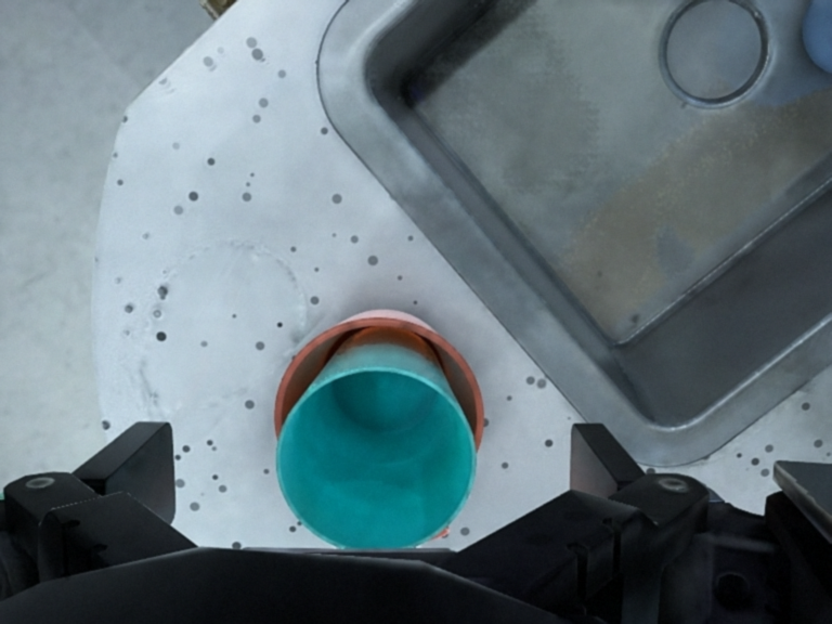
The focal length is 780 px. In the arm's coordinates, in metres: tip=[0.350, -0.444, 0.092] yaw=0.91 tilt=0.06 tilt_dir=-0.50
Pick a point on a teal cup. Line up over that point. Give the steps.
Teal cup: at (347, 443)
Where the gripper would land: (384, 358)
Offset right in the picture ~ -0.011 m
Offset up in the picture ~ -0.023 m
Picture right, in the arm's axes = (cos(yaw), sin(yaw)) = (cos(0.91), sin(0.91)) = (0.614, 0.790)
Picture up, in the arm's axes = (-sin(yaw), cos(yaw)) = (-0.790, 0.614)
Move = offset right * picture right + offset up * picture up = -0.011 * (0.614, 0.790) + (-0.023) * (-0.790, 0.614) = (0.011, -0.023) m
Target = tip + move = (0.350, -0.444) + (0.011, -0.023) = (0.361, -0.467) m
Distance to move = sqrt(0.011**2 + (-0.023)**2) = 0.025 m
Already lined up (within 0.02 m)? 0.025 >= 0.02, so no
